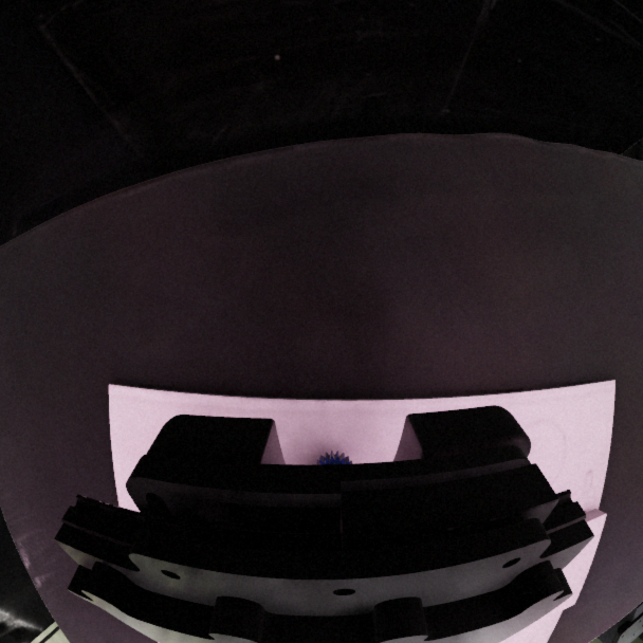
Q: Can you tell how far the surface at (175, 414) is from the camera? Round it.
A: 7 inches
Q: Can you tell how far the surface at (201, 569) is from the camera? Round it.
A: 1 inch
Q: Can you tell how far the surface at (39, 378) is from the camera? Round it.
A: 7 inches
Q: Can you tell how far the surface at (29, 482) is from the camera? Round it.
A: 7 inches
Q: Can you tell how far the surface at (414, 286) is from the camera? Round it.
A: 8 inches
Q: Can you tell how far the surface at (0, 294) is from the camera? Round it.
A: 8 inches
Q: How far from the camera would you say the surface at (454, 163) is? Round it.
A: 8 inches
